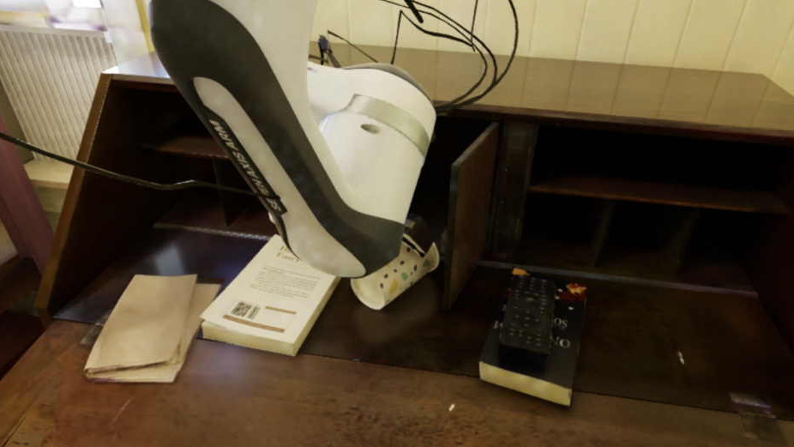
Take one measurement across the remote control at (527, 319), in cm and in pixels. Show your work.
Actual span ≈ 5.7 cm
Edges: (505, 315), (552, 324)
Apparent span = √((552 - 505)² + (324 - 315)²) = 48 px
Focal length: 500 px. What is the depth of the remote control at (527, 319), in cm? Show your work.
Depth = focal length × actual span / apparent span = 500 × 5.7 / 48 = 59.4 cm
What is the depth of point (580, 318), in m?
0.65
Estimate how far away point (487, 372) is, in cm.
58.8
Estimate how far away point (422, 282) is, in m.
0.75
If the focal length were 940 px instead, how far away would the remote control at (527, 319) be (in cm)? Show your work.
Depth = focal length × actual span / apparent span = 940 × 5.7 / 48 = 111.6 cm
